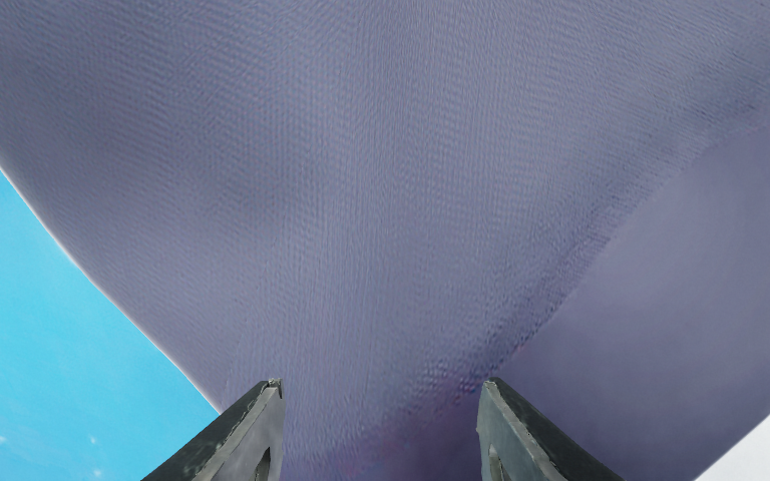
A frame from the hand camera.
How far should the hand move laterally to line up with the spot at x=195, y=162?
A. 8 centimeters to the right B. 8 centimeters to the left
=> B. 8 centimeters to the left
Quick one: lateral offset from the jaws to the spot at x=613, y=157?
A. 10 centimeters to the left B. 10 centimeters to the right
=> B. 10 centimeters to the right
Which way should the end effector shift to line up with the spot at x=423, y=248, left or right?
A. left B. right
=> B. right
vertical gripper-frame offset to the spot at x=613, y=157?
A. 3 centimeters down B. 3 centimeters up
=> B. 3 centimeters up
